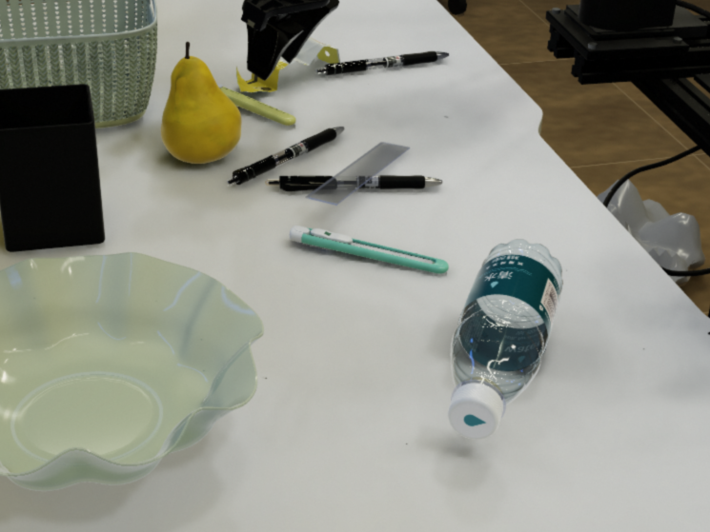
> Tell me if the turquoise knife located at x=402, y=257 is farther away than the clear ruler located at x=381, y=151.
No.
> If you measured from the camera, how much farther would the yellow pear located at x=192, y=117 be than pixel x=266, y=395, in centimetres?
24.1 cm.
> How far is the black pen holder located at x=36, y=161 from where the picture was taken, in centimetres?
89.4 cm.
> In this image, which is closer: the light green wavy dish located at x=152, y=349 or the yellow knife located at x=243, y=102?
The light green wavy dish.
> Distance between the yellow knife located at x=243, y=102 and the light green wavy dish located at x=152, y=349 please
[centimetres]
40.5 cm.
